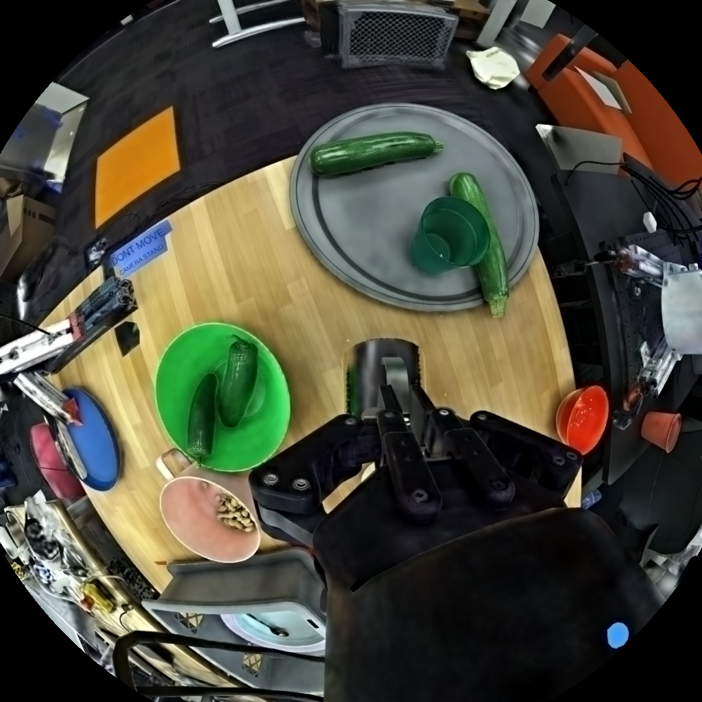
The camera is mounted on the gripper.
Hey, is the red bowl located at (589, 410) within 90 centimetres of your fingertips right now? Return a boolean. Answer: True
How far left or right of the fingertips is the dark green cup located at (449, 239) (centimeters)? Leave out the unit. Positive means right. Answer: 9.6
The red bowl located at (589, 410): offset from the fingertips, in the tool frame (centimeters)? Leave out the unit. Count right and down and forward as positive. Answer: 36.7, 11.0, 13.0
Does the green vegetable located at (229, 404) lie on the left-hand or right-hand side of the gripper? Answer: left
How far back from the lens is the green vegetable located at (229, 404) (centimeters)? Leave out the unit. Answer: 27.3
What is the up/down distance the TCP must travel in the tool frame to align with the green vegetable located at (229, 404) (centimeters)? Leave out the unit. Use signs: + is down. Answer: 5.4
